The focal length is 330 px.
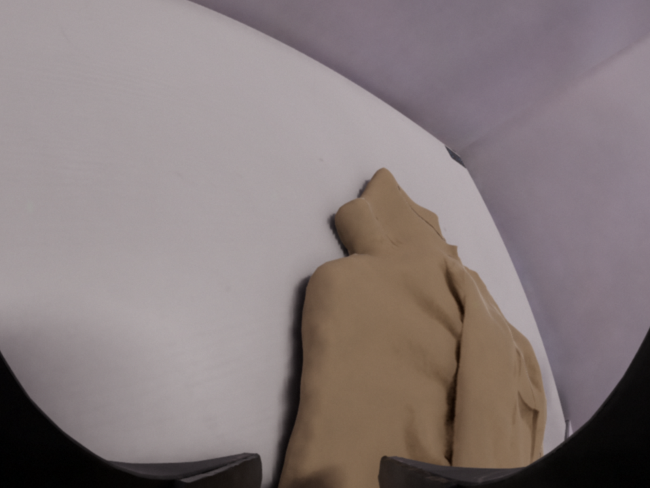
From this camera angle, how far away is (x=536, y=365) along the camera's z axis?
0.837 feet

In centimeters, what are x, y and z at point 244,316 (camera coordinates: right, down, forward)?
(-3.5, 3.1, 13.9)

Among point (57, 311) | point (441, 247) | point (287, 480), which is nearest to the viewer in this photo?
point (57, 311)

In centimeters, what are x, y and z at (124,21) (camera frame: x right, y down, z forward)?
(-13.3, -14.9, 15.8)

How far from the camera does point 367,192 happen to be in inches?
9.76

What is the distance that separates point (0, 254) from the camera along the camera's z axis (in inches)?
2.89

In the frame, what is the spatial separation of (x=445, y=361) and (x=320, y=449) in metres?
0.100

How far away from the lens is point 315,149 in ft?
0.818

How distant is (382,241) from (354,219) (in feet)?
0.086

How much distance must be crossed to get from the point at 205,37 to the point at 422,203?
0.281 meters

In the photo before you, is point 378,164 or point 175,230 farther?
point 378,164

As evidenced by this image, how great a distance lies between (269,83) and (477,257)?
36.8 cm

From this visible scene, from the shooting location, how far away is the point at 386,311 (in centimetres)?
17.5

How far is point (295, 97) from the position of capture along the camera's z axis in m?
0.268

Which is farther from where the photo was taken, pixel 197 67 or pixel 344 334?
pixel 197 67

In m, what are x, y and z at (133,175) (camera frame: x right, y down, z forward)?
(-0.084, -0.030, 0.127)

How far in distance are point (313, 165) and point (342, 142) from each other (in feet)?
0.227

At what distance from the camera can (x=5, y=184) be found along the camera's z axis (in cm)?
8.1

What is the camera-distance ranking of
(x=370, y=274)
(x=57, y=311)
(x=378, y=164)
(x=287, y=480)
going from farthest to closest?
1. (x=378, y=164)
2. (x=370, y=274)
3. (x=287, y=480)
4. (x=57, y=311)

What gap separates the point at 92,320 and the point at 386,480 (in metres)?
0.109

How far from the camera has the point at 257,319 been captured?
0.143 meters

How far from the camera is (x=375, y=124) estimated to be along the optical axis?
384 millimetres

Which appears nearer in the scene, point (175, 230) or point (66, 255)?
point (66, 255)
